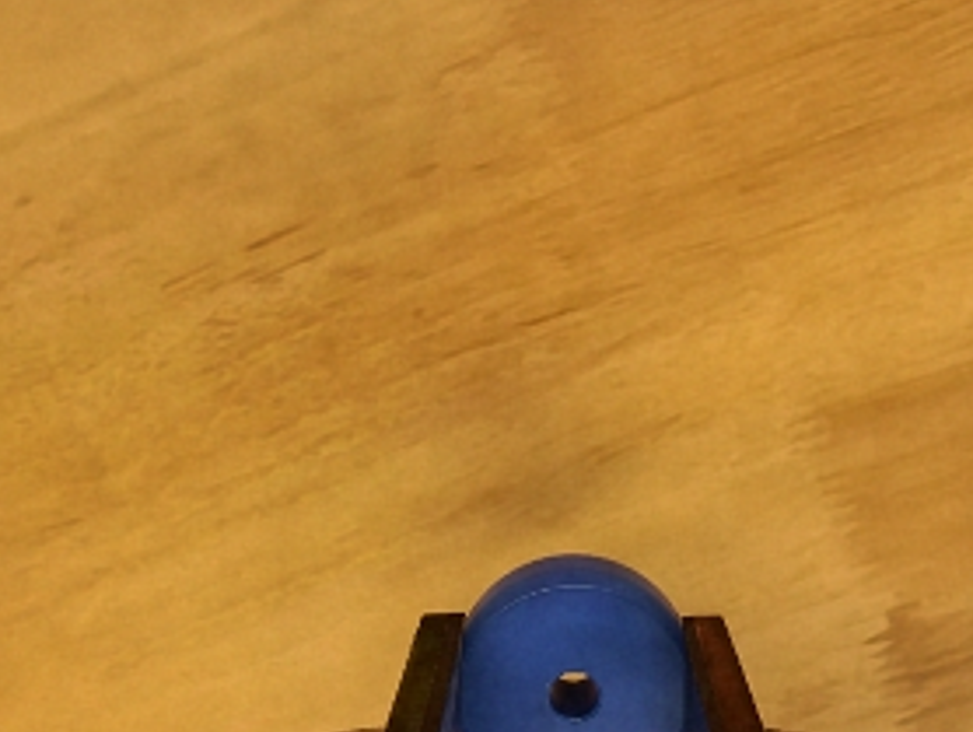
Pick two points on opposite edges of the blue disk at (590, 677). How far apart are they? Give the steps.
Real size ≈ 3.3 cm
Opposite edges: (462, 677), (681, 677)
Apparent size = 681 - 462 = 219 px
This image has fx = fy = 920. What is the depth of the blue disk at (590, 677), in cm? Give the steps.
Distance = focal length × real size / apparent size = 920 × 3.3 / 219 = 13.9 cm
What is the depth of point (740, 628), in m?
0.185
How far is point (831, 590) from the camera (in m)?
0.184
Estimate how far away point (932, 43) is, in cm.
17.1
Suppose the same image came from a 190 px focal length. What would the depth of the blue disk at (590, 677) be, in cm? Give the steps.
Distance = focal length × real size / apparent size = 190 × 3.3 / 219 = 2.9 cm
